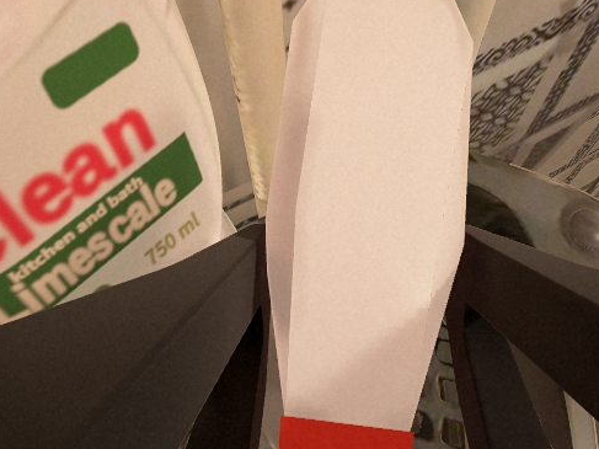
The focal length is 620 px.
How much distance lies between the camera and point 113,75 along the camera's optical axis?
0.450ft

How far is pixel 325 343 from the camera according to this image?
73 mm

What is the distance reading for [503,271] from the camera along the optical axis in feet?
0.237

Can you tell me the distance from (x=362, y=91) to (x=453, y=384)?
390mm

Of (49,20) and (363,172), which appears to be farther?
(49,20)

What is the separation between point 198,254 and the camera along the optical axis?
0.243ft

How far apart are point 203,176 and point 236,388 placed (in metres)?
0.114

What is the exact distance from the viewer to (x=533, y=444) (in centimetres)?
8.0

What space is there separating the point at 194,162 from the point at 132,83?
0.043 m

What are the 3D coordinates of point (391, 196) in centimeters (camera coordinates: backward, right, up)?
(-7.8, 1.2, 0.4)

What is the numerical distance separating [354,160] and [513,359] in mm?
37

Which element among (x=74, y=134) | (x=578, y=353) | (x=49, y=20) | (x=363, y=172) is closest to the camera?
(x=578, y=353)

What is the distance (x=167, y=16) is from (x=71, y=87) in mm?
34

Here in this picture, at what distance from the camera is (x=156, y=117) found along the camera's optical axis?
0.514 feet

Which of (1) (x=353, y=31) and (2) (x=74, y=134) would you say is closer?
(1) (x=353, y=31)

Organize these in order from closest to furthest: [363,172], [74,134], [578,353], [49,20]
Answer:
1. [578,353]
2. [363,172]
3. [49,20]
4. [74,134]

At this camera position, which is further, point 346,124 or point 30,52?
point 30,52

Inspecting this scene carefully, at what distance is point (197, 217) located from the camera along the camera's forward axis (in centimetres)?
20.0

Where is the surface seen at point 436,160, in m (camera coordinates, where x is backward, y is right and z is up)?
(-0.080, 0.018, 0.008)

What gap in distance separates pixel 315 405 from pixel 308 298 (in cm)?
1.2

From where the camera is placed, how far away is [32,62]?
11.8 centimetres

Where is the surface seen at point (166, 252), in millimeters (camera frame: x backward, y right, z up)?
(-196, -41, -9)

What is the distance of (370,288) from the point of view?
7.4cm
